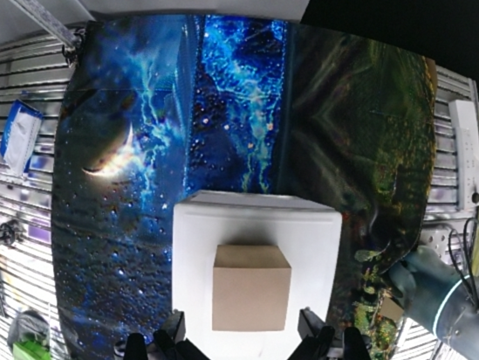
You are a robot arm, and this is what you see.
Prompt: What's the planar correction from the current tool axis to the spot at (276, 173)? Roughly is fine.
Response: right: 7 cm and up: 11 cm

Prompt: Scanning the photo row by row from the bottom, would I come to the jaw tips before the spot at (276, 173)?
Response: yes

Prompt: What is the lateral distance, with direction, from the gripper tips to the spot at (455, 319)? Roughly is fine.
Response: right: 32 cm

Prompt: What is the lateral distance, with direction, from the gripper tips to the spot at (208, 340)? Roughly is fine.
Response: left: 3 cm

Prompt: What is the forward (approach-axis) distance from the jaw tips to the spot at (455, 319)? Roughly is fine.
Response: 4 cm

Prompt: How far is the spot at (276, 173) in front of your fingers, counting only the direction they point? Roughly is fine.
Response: 26 cm

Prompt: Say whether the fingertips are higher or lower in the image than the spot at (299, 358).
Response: higher

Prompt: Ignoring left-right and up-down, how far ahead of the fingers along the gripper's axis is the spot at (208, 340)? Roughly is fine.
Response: 6 cm

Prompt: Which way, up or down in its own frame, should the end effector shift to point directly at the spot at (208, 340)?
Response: down

